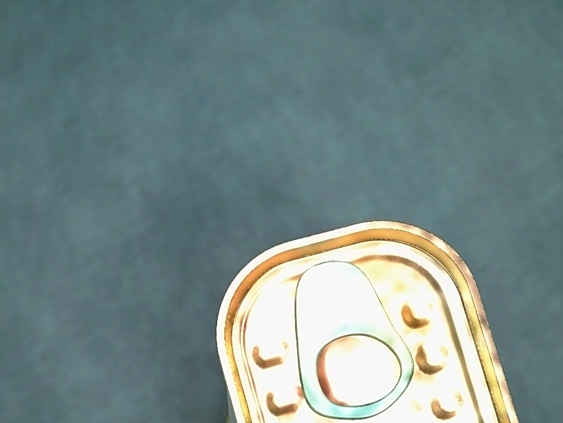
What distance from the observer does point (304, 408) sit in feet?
1.497

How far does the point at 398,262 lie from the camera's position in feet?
1.525

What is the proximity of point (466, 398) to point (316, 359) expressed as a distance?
0.031 meters

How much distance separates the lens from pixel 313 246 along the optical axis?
463 mm

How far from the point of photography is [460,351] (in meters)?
0.460

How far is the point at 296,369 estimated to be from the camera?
459 millimetres

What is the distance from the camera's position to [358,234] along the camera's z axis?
46.4 centimetres

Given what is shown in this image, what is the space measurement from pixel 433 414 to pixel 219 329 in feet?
0.152

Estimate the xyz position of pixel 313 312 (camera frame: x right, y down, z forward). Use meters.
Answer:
(0.006, 0.020, 0.460)

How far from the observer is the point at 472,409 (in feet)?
1.497

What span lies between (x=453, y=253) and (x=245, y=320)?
4.4 centimetres

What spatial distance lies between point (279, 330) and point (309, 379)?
1.2cm

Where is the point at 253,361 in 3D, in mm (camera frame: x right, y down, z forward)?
(-6, 30, 459)

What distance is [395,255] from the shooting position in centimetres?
46.5

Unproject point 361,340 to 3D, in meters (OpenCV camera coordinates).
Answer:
(0.016, 0.026, 0.461)

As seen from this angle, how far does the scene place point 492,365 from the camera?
1.493 ft
